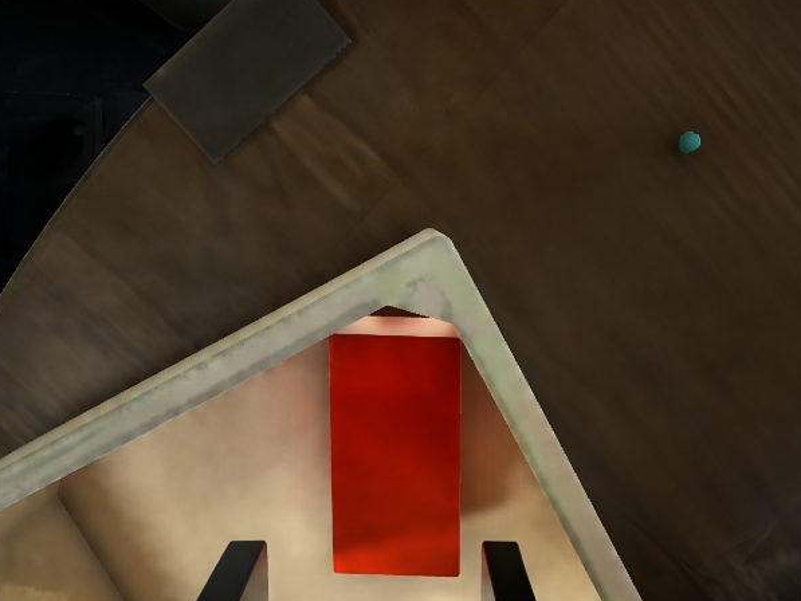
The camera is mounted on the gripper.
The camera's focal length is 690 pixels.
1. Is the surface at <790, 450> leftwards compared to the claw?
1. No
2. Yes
1.
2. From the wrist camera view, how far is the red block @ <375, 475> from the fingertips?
0.025m
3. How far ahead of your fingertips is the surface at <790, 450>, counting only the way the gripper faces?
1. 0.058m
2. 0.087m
1.
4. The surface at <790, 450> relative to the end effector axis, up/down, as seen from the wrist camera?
0.006m up
